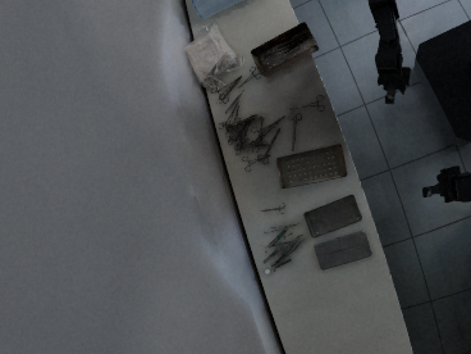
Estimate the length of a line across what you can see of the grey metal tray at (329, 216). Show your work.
Real size ≈ 20.4 cm
Opposite edges: (307, 226), (358, 206)
Size in the image = √((358 − 307)² + (226 − 206)²) = 55 px
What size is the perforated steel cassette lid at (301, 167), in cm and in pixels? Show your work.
Real size ≈ 27.1 cm
Opposite edges: (277, 173), (345, 159)
Size in the image = √((345 − 277)² + (173 − 159)²) = 69 px
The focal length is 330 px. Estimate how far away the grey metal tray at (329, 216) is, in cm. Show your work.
Distance from the camera = focal length × real size / size in the image = 330 × 20.4 / 55 = 122.4 cm
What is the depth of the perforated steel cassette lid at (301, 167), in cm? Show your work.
Distance from the camera = focal length × real size / size in the image = 330 × 27.1 / 69 = 129.6 cm
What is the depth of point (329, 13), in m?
2.178
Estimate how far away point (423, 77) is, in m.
1.727
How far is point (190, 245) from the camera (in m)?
0.991
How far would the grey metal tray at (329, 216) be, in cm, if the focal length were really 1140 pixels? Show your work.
Distance from the camera = focal length × real size / size in the image = 1140 × 20.4 / 55 = 422.8 cm
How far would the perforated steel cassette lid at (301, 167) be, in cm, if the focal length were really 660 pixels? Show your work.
Distance from the camera = focal length × real size / size in the image = 660 × 27.1 / 69 = 259.2 cm
